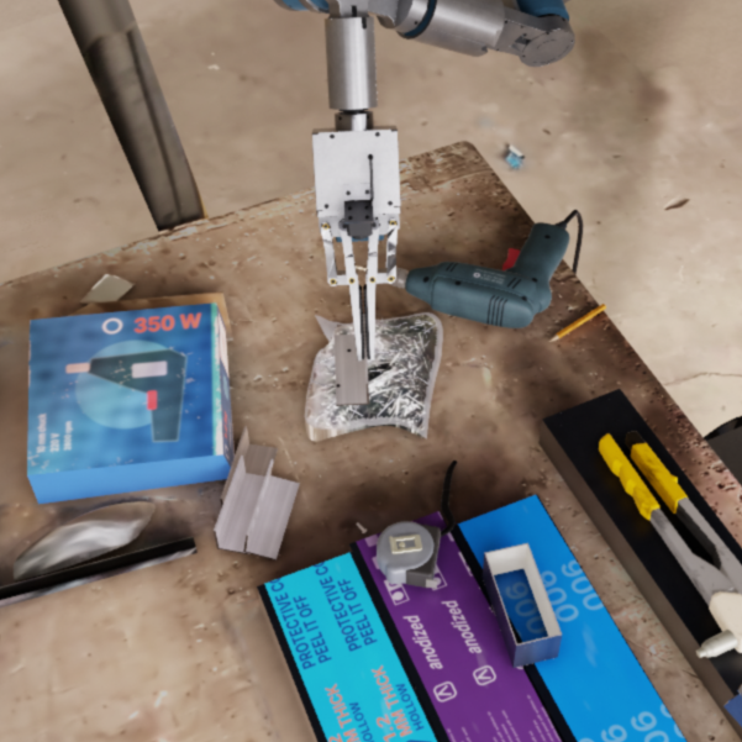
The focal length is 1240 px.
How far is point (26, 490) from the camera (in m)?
1.272
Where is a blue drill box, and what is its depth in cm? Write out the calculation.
Position in the image: (110, 368)
Edge pixels: (28, 412), (229, 393)
Apparent size = √((229 - 28)² + (412 - 393)²) = 202 px
Real size ≈ 20.5 cm
Depth = focal length · real size / apparent size = 1240 · 20.5 / 202 = 125.8 cm
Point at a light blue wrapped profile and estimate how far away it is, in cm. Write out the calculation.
Position in the image: (368, 712)
Edge pixels: (302, 718), (407, 670)
Apparent size = √((407 - 302)² + (718 - 670)²) = 115 px
Real size ≈ 10.0 cm
Depth = focal length · real size / apparent size = 1240 · 10.0 / 115 = 107.8 cm
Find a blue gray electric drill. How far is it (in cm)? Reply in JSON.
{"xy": [477, 291], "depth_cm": 139.9}
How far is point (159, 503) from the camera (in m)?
1.263
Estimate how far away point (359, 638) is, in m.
1.117
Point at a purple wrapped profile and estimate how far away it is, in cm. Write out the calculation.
Position in the image: (435, 646)
Edge pixels: (419, 697), (507, 650)
Apparent size = √((507 - 419)² + (697 - 650)²) = 100 px
Real size ≈ 9.0 cm
Depth = focal length · real size / apparent size = 1240 · 9.0 / 100 = 111.6 cm
